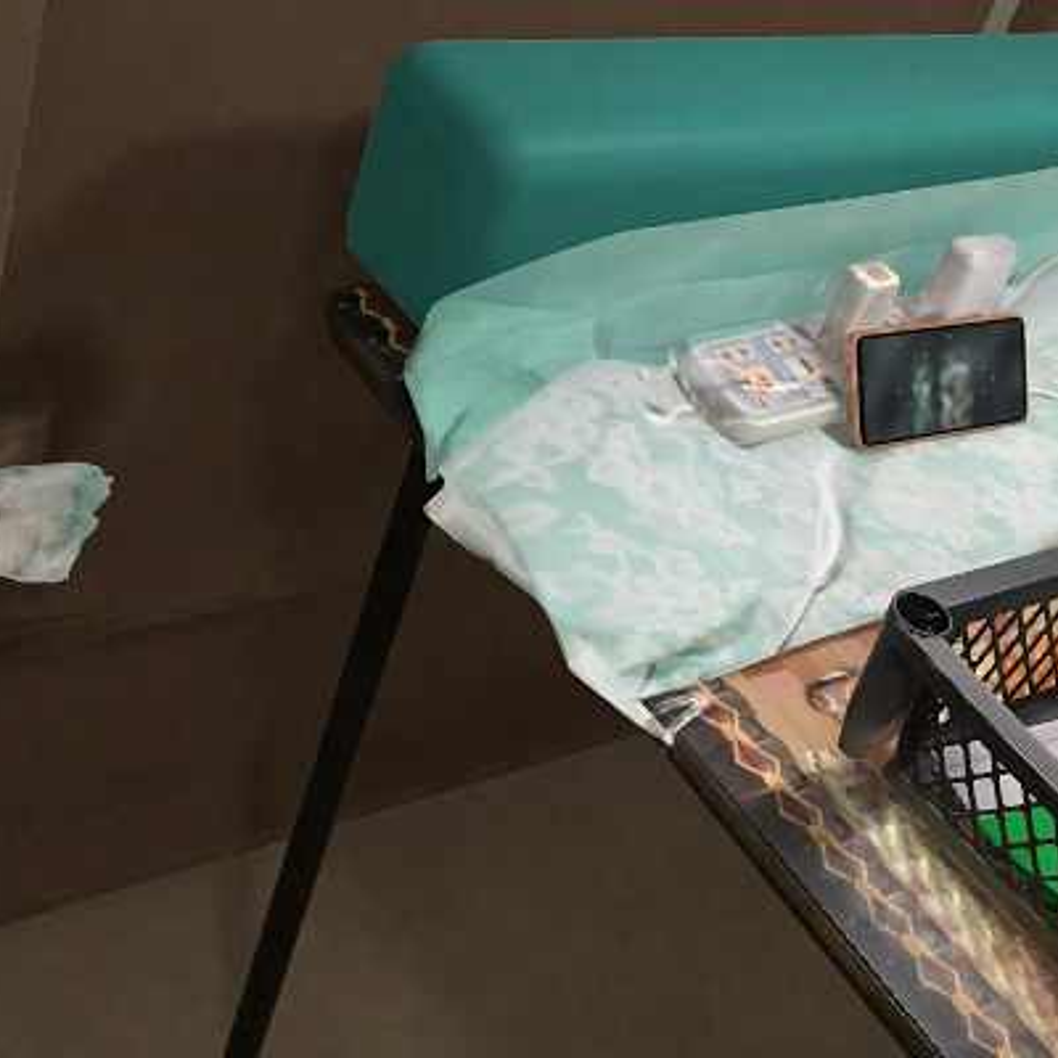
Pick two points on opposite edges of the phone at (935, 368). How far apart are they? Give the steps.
Real size ≈ 7.5 cm
Opposite edges: (930, 322), (944, 438)
Apparent size = √((944 − 930)² + (438 − 322)²) = 117 px
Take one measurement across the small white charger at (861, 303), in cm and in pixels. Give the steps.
Real size ≈ 6.9 cm
Opposite edges: (836, 364), (878, 262)
Apparent size = √((878 − 836)² + (364 − 262)²) = 110 px
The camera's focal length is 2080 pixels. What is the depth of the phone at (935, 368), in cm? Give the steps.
Depth = focal length × real size / apparent size = 2080 × 7.5 / 117 = 133.3 cm
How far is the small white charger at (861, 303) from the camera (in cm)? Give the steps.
Depth = focal length × real size / apparent size = 2080 × 6.9 / 110 = 130.5 cm
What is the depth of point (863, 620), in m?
1.152
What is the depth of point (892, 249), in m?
1.388
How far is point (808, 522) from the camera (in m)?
1.206
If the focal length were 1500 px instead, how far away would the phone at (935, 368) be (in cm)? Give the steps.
Depth = focal length × real size / apparent size = 1500 × 7.5 / 117 = 96.2 cm
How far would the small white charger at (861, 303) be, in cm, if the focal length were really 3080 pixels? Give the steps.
Depth = focal length × real size / apparent size = 3080 × 6.9 / 110 = 193.2 cm
